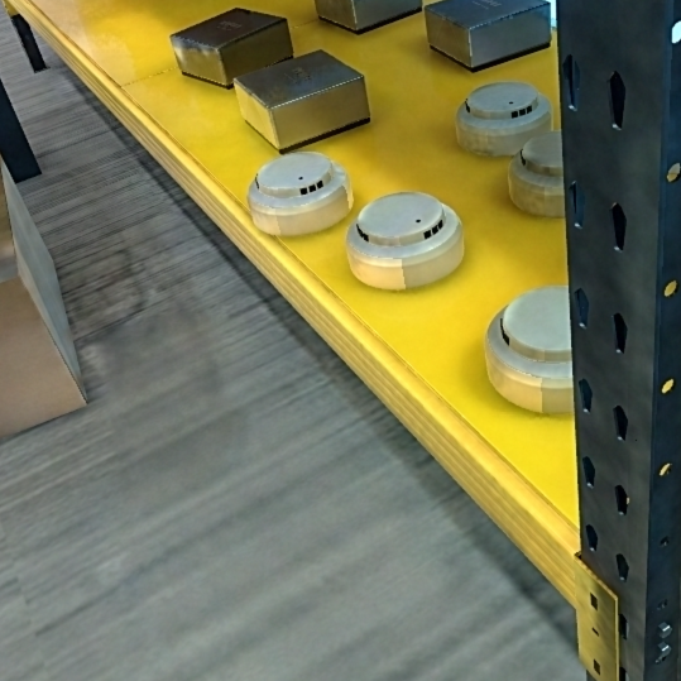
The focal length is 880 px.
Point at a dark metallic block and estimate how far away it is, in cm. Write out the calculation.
Location: (221, 36)
Edge pixels: (179, 70), (287, 25)
Size in the image = √((287 − 179)² + (70 − 25)²) = 117 px
Physical size ≈ 15.7 cm
Depth = focal length × physical size / size in the image = 880 × 15.7 / 117 = 118.1 cm
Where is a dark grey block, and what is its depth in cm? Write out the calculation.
Location: (495, 24)
Edge pixels: (429, 45), (550, 8)
Size in the image = √((550 − 429)² + (45 − 8)²) = 127 px
Physical size ≈ 15.4 cm
Depth = focal length × physical size / size in the image = 880 × 15.4 / 127 = 106.7 cm
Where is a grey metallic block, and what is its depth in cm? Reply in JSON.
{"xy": [291, 97], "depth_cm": 90.2}
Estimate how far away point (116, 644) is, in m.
0.74
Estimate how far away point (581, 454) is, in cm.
41.4
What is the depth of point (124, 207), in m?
1.39
